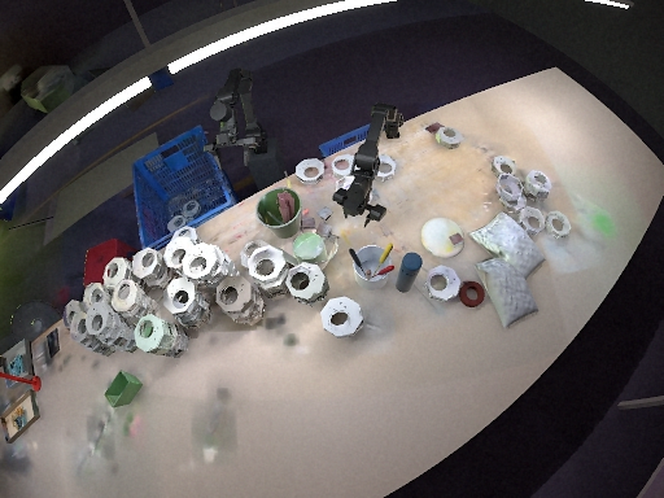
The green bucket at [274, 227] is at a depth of 1026 millimetres.
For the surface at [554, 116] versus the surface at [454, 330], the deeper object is the surface at [554, 116].
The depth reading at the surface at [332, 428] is 844 millimetres.
